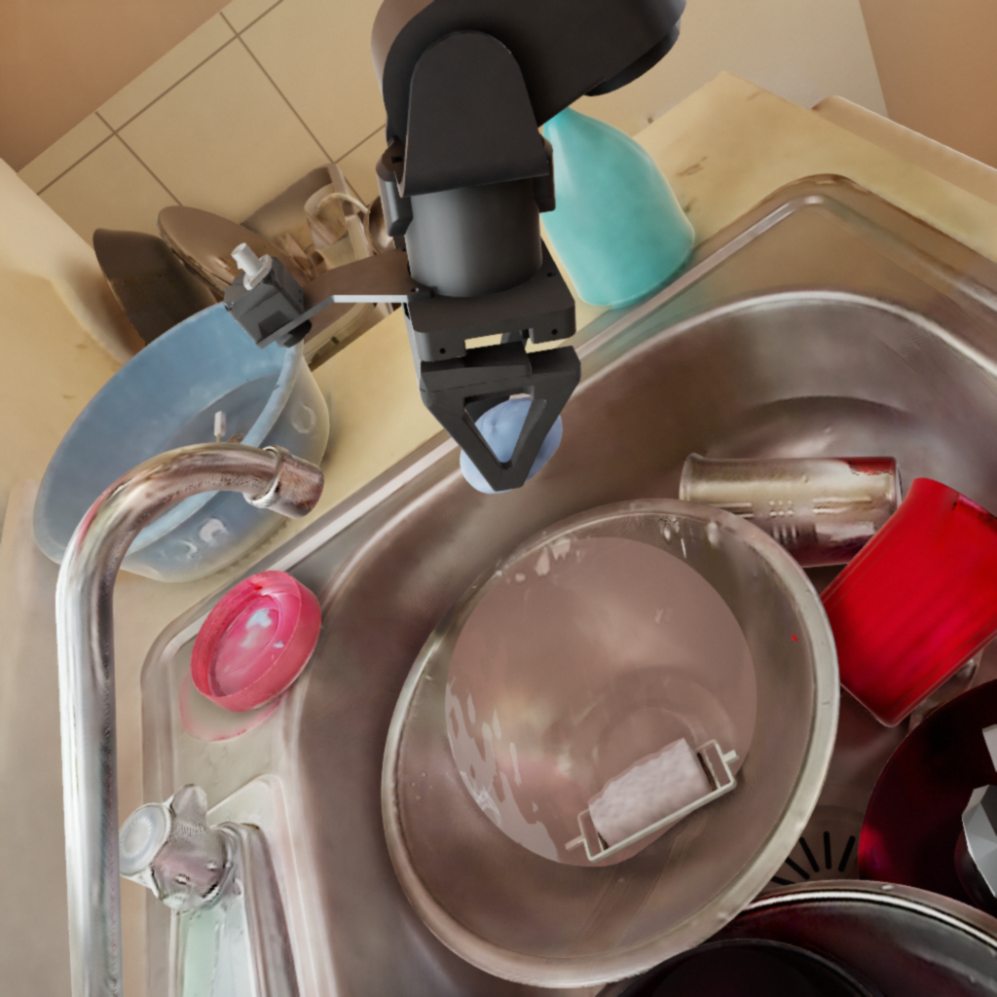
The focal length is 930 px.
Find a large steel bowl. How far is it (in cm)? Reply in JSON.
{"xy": [500, 830], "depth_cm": 56.4}
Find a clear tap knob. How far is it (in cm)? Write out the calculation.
Location: (168, 849)
Opposite edges: (145, 804), (203, 904)
Apparent size = √((203 - 145)² + (904 - 804)²) = 116 px
Actual size ≈ 5.8 cm
Depth = focal length × actual size / apparent size = 930 × 5.8 / 116 = 46.5 cm
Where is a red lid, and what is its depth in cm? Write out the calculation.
Location: (232, 654)
Opposite edges: (211, 700), (300, 582)
Apparent size = √((300 - 211)² + (700 - 582)²) = 148 px
Actual size ≈ 8.6 cm
Depth = focal length × actual size / apparent size = 930 × 8.6 / 148 = 54.0 cm
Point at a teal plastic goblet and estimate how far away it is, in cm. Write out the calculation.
Location: (608, 219)
Opposite edges: (546, 233), (660, 170)
Apparent size = √((660 - 546)² + (233 - 170)²) = 130 px
Actual size ≈ 7.9 cm
Depth = focal length × actual size / apparent size = 930 × 7.9 / 130 = 56.5 cm
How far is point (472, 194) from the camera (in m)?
0.353
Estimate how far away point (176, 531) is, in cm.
59.3
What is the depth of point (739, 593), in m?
0.544
